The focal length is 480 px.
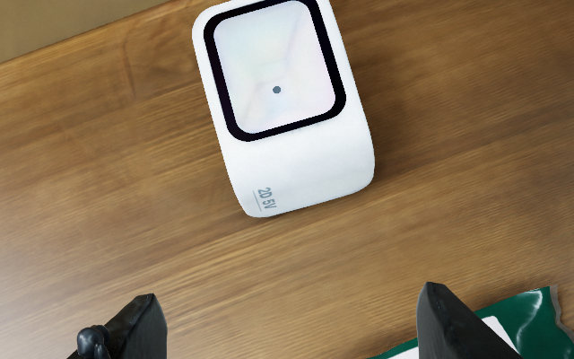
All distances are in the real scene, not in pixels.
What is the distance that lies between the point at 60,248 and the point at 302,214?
0.175 m

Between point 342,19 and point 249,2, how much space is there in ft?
0.409

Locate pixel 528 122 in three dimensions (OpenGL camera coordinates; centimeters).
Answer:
(16.8, 4.0, -33.1)

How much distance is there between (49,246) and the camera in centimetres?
34.1

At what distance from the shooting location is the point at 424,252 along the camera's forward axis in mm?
303

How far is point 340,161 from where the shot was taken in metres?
0.286

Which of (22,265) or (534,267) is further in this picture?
(22,265)

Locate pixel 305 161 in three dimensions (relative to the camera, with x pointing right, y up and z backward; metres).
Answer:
(0.011, 0.011, -0.282)

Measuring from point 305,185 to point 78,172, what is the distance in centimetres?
18.4

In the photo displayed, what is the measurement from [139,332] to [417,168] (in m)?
0.272

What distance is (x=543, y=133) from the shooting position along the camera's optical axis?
326 millimetres

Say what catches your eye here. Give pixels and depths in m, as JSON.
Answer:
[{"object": "white barcode scanner", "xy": [308, 118], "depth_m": 0.281}]

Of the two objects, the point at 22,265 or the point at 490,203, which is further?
the point at 22,265

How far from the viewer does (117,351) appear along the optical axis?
0.074m

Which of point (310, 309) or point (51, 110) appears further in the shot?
point (51, 110)

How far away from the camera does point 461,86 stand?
0.350m

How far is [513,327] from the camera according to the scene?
26.0 cm

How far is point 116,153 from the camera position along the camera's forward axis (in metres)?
0.367
